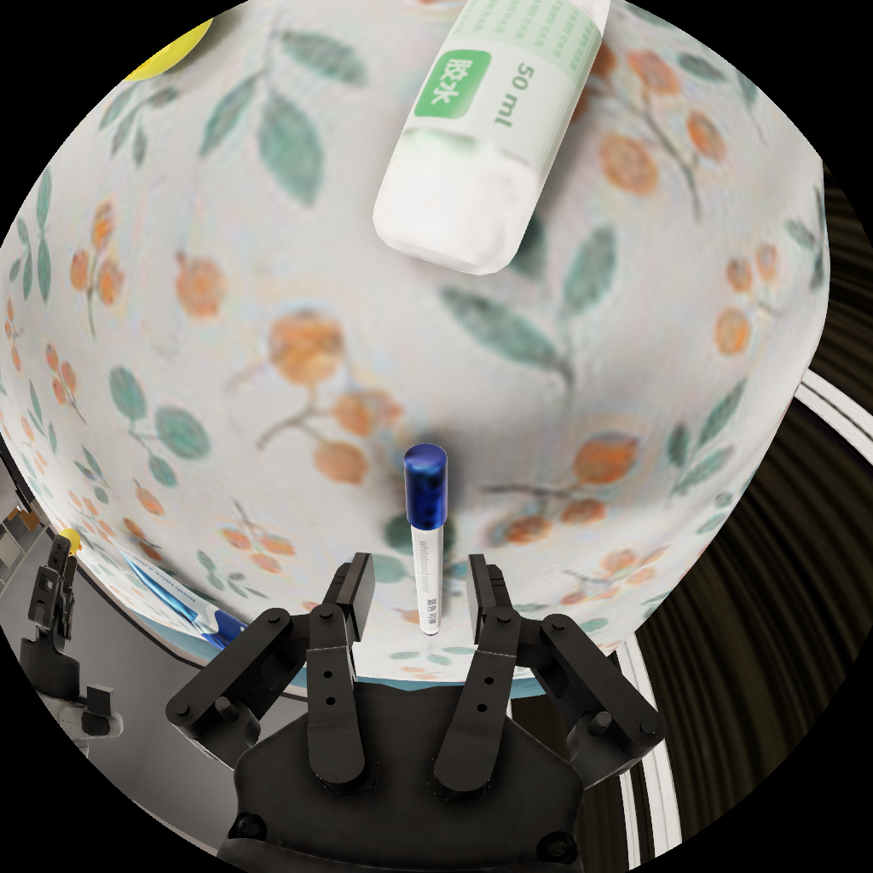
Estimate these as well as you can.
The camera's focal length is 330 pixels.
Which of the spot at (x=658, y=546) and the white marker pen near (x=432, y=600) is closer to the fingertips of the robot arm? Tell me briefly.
My pick is the white marker pen near (x=432, y=600).
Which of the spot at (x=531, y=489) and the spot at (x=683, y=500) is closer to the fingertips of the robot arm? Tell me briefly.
My pick is the spot at (x=531, y=489).
